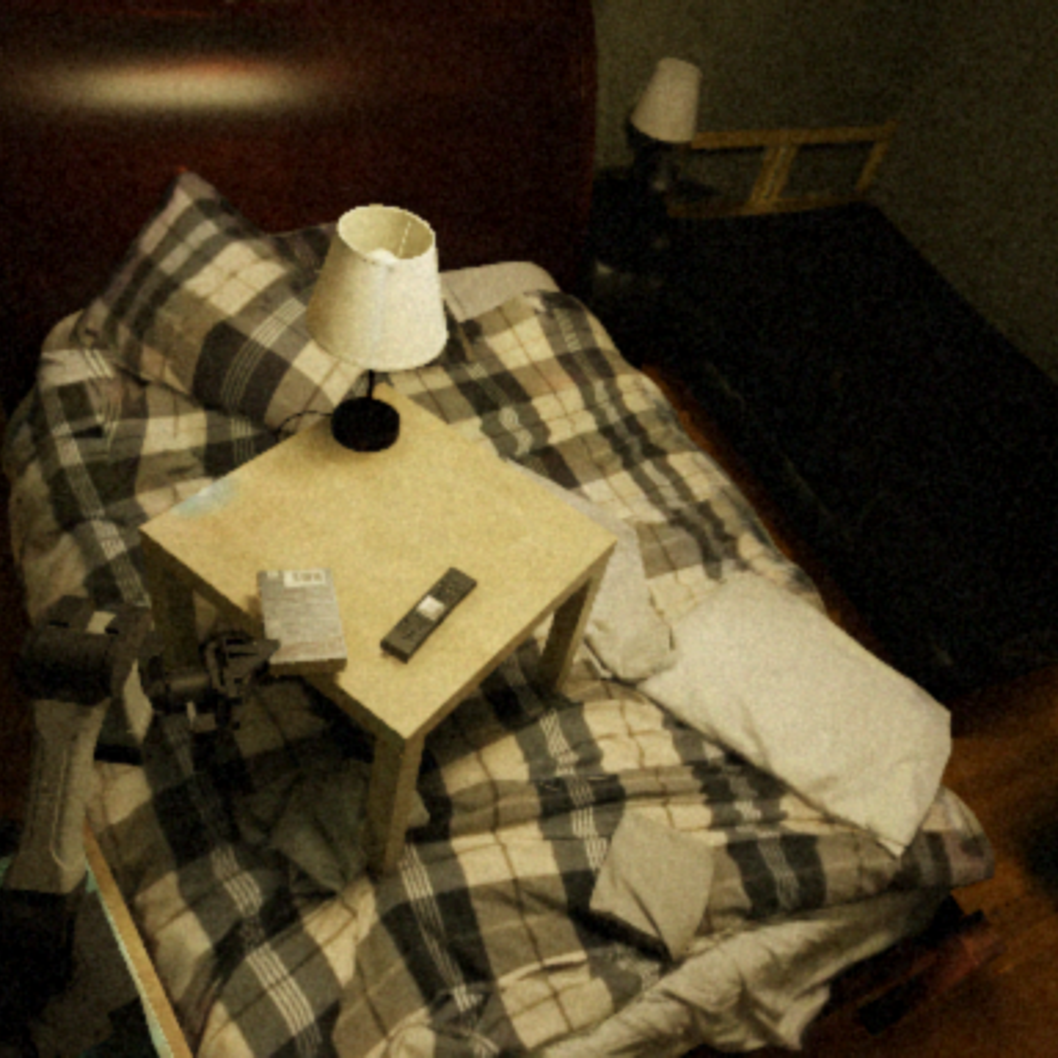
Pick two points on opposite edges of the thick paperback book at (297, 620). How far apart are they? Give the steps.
Physical size ≈ 10.6 cm
Endpoints: (262, 625), (338, 616)
Apparent size = √((338 - 262)² + (625 - 616)²) = 77 px
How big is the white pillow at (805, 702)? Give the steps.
Physical size ≈ 59.5 cm
Endpoints: (677, 621), (939, 788)
Apparent size = √((939 - 677)² + (788 - 621)²) = 311 px
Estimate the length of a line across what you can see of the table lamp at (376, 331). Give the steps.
Physical size ≈ 41.4 cm
Endpoints: (376, 207), (376, 451)
Apparent size = 451 - 207 = 244 px
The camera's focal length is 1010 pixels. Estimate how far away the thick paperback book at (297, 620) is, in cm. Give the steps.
Depth = focal length × physical size / apparent size = 1010 × 10.6 / 77 = 139.0 cm
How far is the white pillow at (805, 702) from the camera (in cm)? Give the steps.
Depth = focal length × physical size / apparent size = 1010 × 59.5 / 311 = 193.2 cm
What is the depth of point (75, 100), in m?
2.258
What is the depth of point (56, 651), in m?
0.993
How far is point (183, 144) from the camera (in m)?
2.394
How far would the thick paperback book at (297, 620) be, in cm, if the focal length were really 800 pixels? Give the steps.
Depth = focal length × physical size / apparent size = 800 × 10.6 / 77 = 110.1 cm
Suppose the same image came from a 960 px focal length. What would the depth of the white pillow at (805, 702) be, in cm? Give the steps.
Depth = focal length × physical size / apparent size = 960 × 59.5 / 311 = 183.7 cm
